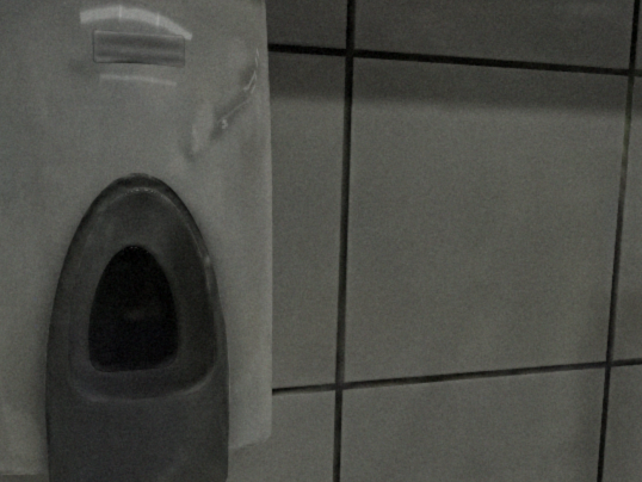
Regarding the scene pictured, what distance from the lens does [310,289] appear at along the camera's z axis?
18.12 inches

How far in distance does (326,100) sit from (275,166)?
0.049 m

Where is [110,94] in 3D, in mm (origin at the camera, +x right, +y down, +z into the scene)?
(-87, -61, 318)

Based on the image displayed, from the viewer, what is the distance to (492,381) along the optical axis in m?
0.511

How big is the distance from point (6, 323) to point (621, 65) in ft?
1.340

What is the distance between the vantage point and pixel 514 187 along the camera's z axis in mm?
495

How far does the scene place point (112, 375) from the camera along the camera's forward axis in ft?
1.047

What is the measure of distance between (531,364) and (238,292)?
255mm

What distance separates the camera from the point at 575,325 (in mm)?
526

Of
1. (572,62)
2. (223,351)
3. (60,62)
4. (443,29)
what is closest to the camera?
(60,62)

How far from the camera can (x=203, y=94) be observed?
333 mm

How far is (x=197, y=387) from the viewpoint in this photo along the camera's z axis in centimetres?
33.2

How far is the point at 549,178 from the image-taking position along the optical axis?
50.2 cm

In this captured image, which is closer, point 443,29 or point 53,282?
point 53,282

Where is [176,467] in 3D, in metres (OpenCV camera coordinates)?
(-0.062, 0.097, 0.333)

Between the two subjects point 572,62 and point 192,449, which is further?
point 572,62

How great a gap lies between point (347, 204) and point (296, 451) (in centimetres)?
15.5

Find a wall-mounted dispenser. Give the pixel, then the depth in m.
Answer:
(168, 371), 0.326 m
